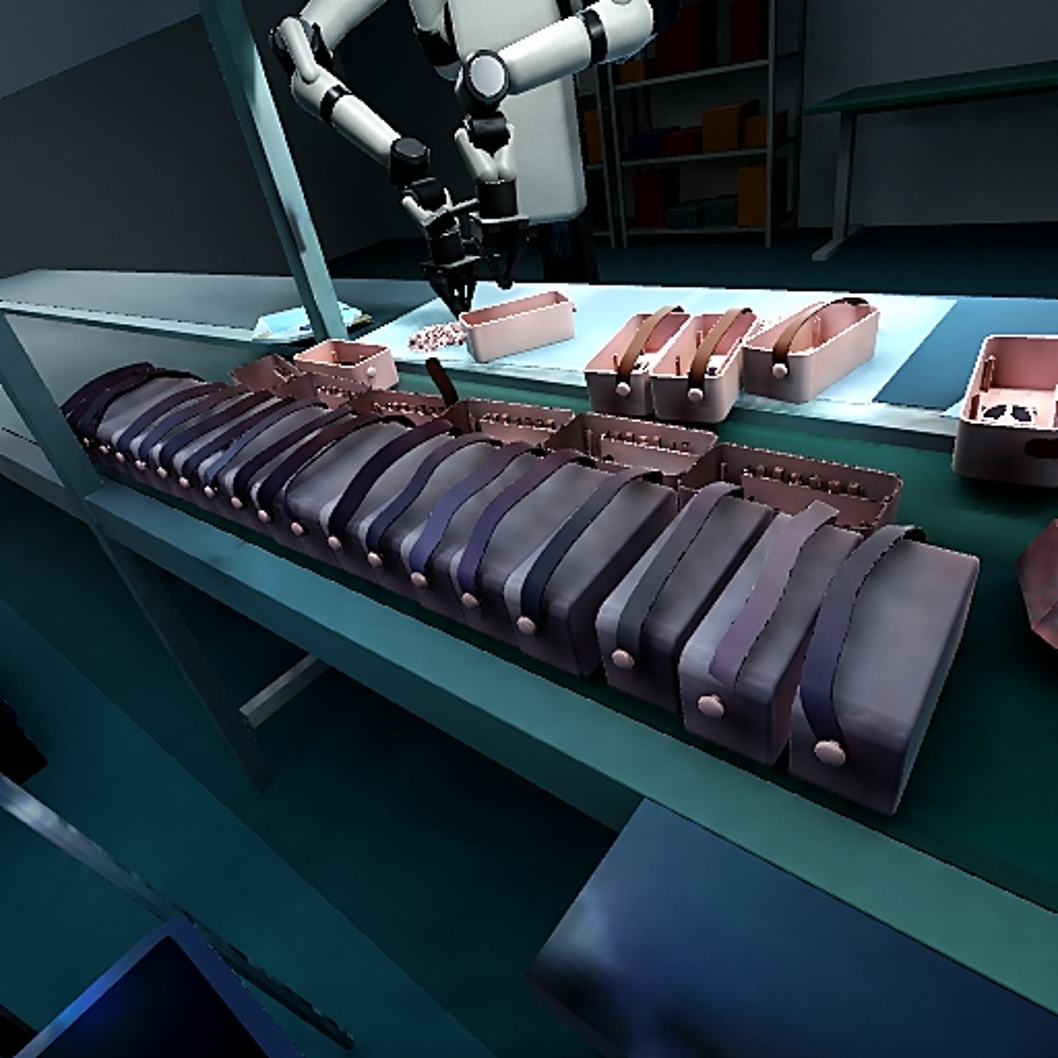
length of the pink box seen at (507, 337) (cm) = 18.2
